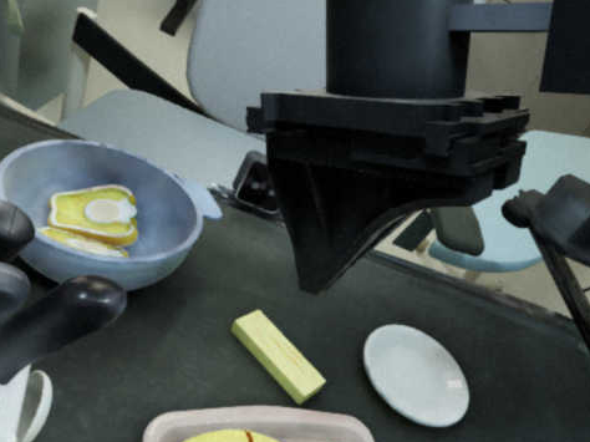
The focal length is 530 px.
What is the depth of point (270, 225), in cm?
49.6
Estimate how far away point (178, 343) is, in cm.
35.6
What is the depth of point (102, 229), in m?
0.366
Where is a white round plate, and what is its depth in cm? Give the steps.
Pixel: (410, 361)
Endpoints: (372, 332), (459, 419)
Apparent span = sqrt((459 - 372)^2 + (419 - 332)^2) = 123 px
Physical span: about 9.8 cm
Distance = focal length * physical span / apparent span = 530 * 9.8 / 123 = 42.2 cm
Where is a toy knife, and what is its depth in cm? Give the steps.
Pixel: (45, 330)
Endpoints: (30, 303), (58, 350)
Apparent span = sqrt((58 - 30)^2 + (350 - 303)^2) = 55 px
Physical span: about 1.7 cm
Distance = focal length * physical span / apparent span = 530 * 1.7 / 55 = 16.4 cm
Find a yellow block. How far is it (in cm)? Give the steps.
Pixel: (301, 371)
Endpoints: (242, 316), (313, 394)
Apparent span = sqrt((313 - 242)^2 + (394 - 316)^2) = 105 px
Physical span: about 7.7 cm
Distance = focal length * physical span / apparent span = 530 * 7.7 / 105 = 38.9 cm
